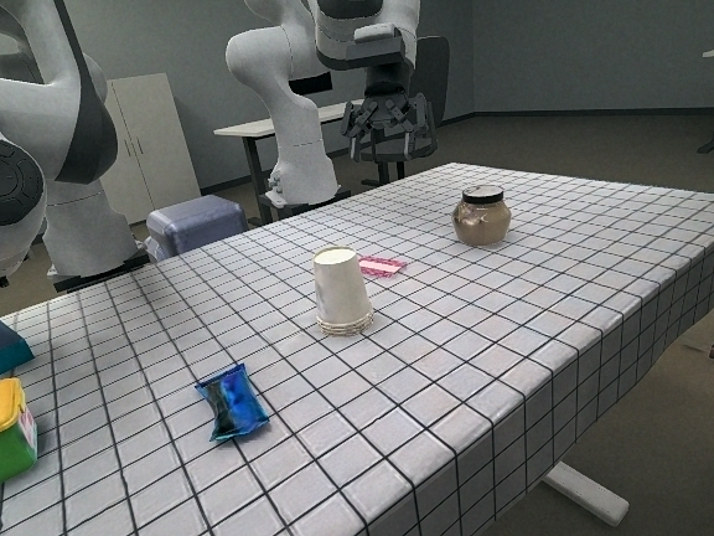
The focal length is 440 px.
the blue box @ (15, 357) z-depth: 0.565 meters
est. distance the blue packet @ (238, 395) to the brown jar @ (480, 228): 0.452 meters
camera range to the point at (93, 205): 0.800 meters
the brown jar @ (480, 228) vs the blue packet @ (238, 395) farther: the brown jar
